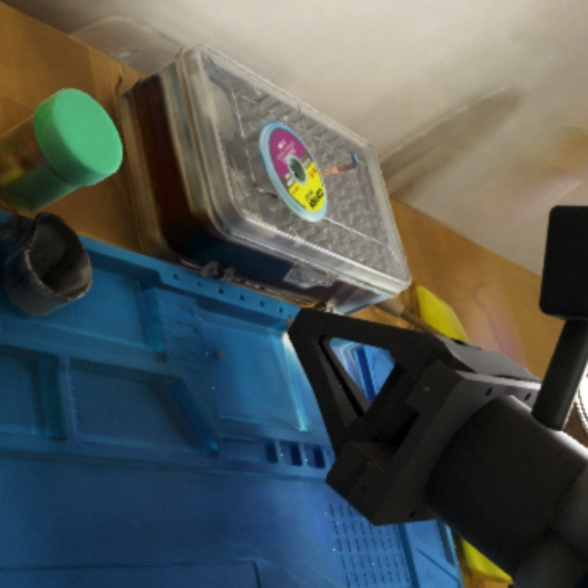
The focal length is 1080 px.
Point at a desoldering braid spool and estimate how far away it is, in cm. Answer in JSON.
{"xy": [276, 154], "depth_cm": 46.9}
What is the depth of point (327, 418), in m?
0.449
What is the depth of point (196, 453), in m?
0.434
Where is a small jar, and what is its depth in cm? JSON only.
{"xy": [12, 172], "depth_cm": 38.8}
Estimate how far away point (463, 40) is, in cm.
57.5
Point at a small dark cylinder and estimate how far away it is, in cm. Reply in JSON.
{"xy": [49, 271], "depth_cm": 39.4}
